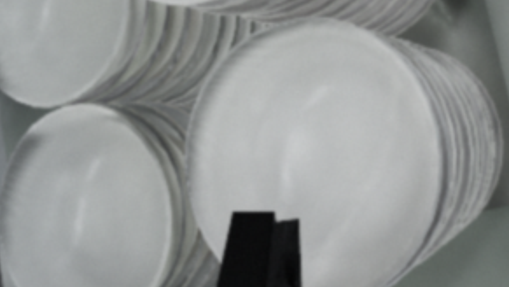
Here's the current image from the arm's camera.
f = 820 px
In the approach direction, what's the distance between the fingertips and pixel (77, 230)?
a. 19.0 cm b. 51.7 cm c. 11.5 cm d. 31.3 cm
c
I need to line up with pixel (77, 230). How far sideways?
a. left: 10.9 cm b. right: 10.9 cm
a
